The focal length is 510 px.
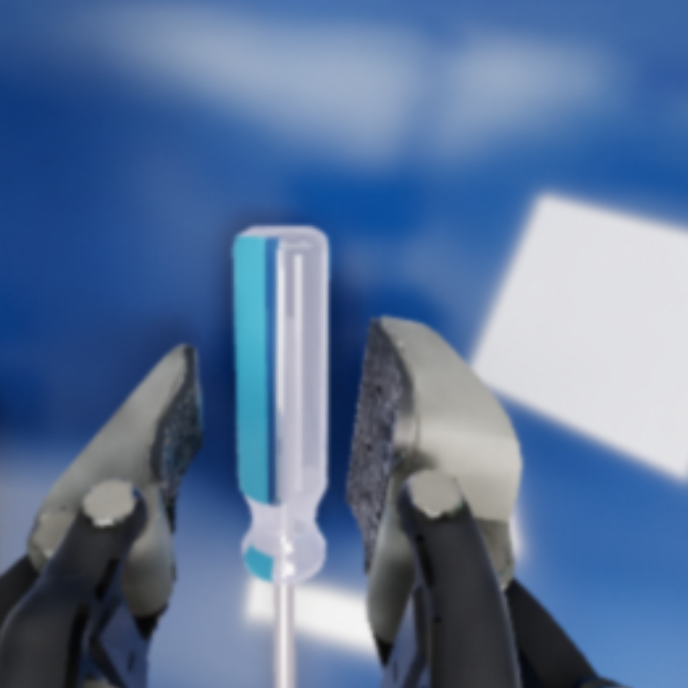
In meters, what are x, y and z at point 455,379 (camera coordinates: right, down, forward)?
(0.017, 0.006, 0.088)

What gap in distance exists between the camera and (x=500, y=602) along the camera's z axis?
0.221ft

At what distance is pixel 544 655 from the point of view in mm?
82

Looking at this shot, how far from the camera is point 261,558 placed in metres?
0.13

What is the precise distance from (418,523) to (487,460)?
17mm

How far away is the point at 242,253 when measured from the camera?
0.364 feet

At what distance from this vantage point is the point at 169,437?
0.10 m

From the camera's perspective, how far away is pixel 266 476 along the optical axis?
12.1 cm

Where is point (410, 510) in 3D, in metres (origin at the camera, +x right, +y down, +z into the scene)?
(0.009, 0.023, 0.076)

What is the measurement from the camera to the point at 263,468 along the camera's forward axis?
0.396ft

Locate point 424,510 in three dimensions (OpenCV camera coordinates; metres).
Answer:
(0.010, 0.023, 0.075)

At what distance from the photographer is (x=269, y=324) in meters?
0.11

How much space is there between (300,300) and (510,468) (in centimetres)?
5.3

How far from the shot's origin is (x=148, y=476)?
0.09 metres

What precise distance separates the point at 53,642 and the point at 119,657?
0.02m

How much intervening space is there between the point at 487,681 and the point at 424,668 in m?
0.01
